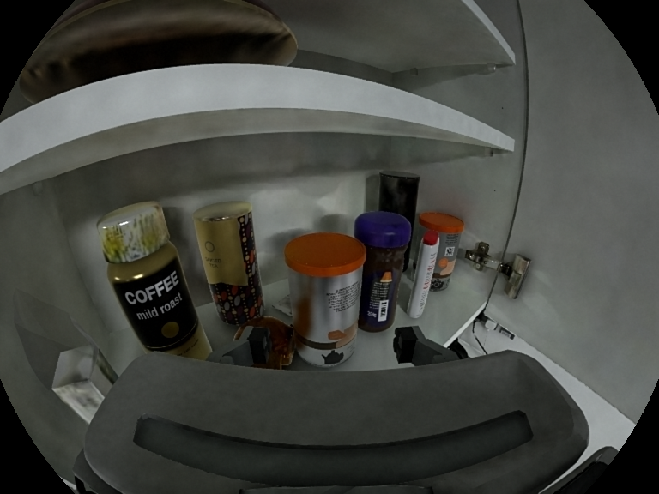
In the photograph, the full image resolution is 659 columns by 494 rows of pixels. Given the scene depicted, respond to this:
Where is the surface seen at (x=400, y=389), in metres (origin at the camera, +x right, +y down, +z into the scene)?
(0.027, 0.055, 0.081)

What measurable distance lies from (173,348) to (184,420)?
0.545ft

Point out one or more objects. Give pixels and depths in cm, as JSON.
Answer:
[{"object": "orange lid", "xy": [317, 259], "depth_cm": 20.6}, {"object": "white container", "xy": [424, 257], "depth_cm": 28.2}, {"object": "silver can", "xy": [318, 297], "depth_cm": 20.7}, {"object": "patterned tea tin", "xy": [231, 268], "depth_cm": 27.0}]

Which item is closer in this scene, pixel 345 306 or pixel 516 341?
pixel 345 306

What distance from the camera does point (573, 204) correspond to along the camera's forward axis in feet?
0.645

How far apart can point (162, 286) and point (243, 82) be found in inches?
6.92

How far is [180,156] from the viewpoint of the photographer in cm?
25.3

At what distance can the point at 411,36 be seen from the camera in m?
0.212

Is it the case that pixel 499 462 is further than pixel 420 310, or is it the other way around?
pixel 420 310

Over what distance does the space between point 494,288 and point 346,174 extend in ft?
1.054

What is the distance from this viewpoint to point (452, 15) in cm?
14.1

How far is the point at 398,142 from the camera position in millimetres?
434

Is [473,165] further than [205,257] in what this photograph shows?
Yes

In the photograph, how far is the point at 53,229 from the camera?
15.0cm

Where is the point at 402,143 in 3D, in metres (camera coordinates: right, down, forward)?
(0.141, -0.198, 0.426)

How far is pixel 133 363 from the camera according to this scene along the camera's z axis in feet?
0.266

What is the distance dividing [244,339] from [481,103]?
0.416 metres

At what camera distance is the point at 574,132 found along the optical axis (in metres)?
0.169
